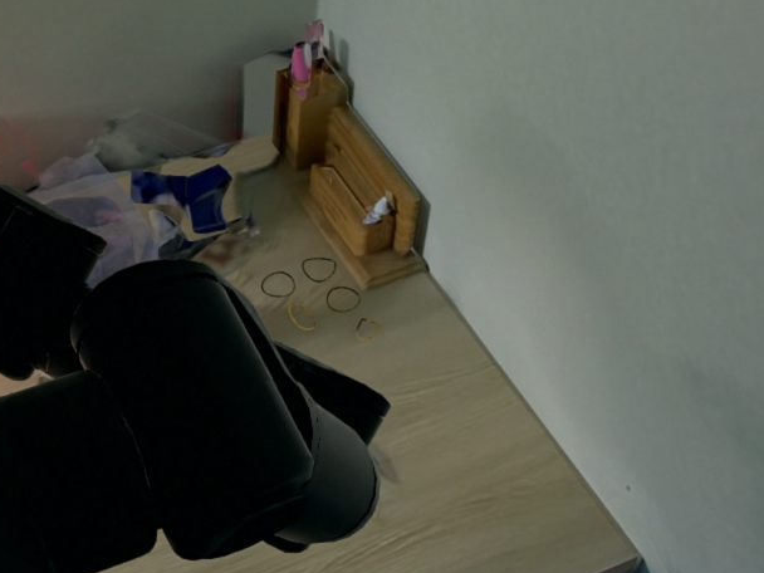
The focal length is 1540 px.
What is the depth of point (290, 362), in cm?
109.9
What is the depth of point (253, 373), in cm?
78.3
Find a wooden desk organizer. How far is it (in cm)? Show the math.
Location: (366, 199)
Edge pixels: (276, 75), (409, 275)
Apparent size = √((409 − 276)² + (275 − 75)²) = 240 px
True size ≈ 24.3 cm
Distance = focal length × true size ÷ apparent size = 1540 × 24.3 ÷ 240 = 155.9 cm
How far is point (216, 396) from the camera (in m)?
0.765
